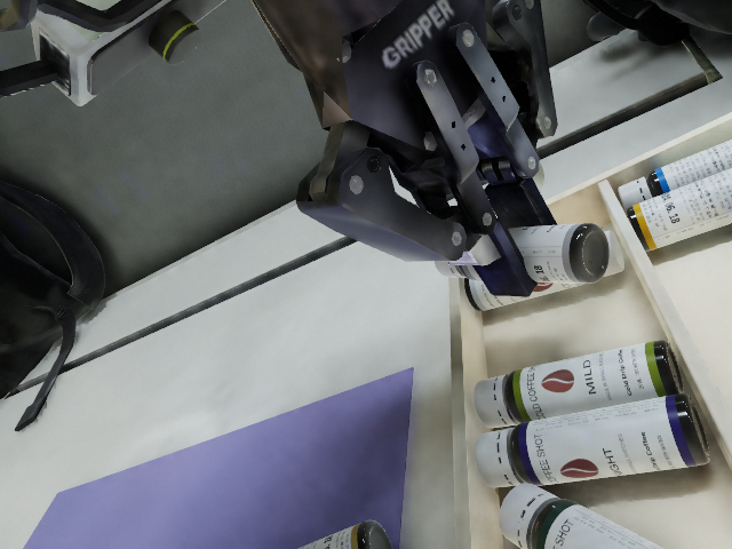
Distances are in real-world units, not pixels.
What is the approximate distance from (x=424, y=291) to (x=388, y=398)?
0.297 feet

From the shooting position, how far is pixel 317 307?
1.509ft

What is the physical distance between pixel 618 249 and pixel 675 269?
2.7 cm

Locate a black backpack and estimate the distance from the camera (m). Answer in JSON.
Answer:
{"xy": [28, 301], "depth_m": 0.775}

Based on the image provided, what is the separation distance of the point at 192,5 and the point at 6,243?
0.693 m

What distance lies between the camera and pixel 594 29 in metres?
0.484

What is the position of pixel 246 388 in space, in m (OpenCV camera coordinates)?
(-0.086, 0.082, 0.427)

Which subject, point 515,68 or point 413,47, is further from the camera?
point 515,68

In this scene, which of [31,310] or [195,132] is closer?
[195,132]

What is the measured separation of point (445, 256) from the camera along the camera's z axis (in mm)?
210

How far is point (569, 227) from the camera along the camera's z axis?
0.762 ft

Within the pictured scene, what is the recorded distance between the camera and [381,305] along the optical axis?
1.334ft

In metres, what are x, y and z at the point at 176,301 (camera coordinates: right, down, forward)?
(-0.212, 0.030, 0.665)

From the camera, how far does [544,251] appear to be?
0.767 ft

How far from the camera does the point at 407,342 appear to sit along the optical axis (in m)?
0.357

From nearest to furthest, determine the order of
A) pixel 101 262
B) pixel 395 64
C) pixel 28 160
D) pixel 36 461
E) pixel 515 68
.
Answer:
1. pixel 395 64
2. pixel 515 68
3. pixel 36 461
4. pixel 28 160
5. pixel 101 262

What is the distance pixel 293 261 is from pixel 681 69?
0.349 metres

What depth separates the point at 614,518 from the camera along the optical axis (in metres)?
0.206
